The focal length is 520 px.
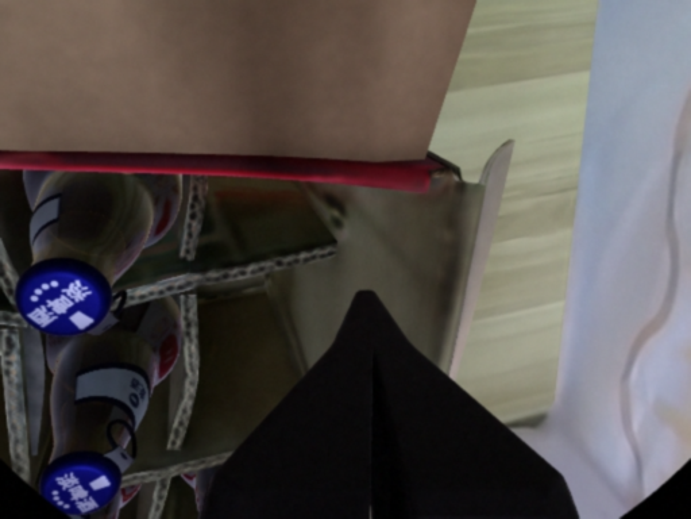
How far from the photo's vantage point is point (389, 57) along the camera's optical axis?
0.379ft

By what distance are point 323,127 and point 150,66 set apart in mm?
40

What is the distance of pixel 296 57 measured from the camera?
0.109 meters

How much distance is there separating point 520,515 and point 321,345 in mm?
219

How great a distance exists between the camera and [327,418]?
0.242ft

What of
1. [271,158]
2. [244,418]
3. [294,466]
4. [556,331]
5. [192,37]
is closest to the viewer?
[294,466]

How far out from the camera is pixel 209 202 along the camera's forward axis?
1.043ft

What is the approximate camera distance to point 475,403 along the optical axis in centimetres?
7.8

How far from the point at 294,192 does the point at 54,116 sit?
0.705 feet

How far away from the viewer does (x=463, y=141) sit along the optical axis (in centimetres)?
42.9

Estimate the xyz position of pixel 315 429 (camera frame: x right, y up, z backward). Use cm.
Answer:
(-0.4, -2.3, -7.1)

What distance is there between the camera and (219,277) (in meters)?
0.234

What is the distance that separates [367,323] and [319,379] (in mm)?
26

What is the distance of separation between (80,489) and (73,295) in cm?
8.1

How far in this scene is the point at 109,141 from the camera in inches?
4.42

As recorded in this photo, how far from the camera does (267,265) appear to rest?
0.239m

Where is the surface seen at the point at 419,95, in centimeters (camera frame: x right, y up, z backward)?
(1.8, 3.9, -12.5)

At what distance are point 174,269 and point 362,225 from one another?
89mm

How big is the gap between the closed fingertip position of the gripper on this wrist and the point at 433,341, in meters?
0.032

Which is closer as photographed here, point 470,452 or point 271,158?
point 470,452

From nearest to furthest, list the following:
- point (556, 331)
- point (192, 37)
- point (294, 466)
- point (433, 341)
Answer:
point (294, 466)
point (192, 37)
point (433, 341)
point (556, 331)

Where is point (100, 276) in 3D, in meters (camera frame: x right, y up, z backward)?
(-0.080, -0.005, -0.169)

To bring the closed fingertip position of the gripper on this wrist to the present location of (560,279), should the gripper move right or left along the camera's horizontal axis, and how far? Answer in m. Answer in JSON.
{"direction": "right", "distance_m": 0.209}

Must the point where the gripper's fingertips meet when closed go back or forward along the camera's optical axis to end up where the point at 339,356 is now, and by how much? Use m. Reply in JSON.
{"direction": "back", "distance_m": 0.042}

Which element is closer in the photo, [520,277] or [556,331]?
[520,277]

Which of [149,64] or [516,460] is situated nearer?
[516,460]

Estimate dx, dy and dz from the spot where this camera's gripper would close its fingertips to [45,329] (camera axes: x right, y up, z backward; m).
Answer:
(-0.102, -0.010, -0.033)
